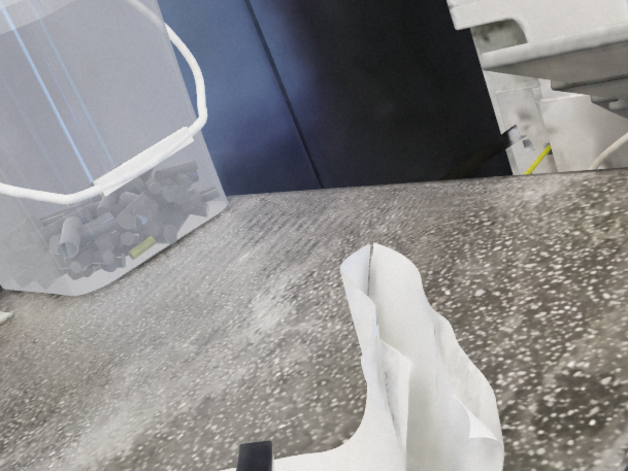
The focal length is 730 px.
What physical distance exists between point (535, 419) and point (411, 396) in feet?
0.162

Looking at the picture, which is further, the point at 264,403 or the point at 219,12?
the point at 219,12

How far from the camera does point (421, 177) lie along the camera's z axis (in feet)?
3.623

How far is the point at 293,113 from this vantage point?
0.943 metres

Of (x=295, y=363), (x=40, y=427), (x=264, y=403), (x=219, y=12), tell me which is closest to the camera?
(x=264, y=403)

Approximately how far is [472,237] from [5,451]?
0.838 feet

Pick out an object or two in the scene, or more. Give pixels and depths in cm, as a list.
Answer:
- clear plastic bucket (83,124): 50.7 cm

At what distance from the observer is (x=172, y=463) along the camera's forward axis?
0.289 meters

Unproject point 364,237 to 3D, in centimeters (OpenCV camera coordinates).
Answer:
(3.0, 0.1, 43.0)

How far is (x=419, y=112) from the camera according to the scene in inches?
43.33

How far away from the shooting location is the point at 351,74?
1006mm

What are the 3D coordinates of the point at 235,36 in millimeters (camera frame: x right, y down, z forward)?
(-93, -238, 878)

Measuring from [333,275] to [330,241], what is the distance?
0.171 feet

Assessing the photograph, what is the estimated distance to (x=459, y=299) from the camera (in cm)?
32.0

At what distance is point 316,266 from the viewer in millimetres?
418

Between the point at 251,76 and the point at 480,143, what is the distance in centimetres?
46.8

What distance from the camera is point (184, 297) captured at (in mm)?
456
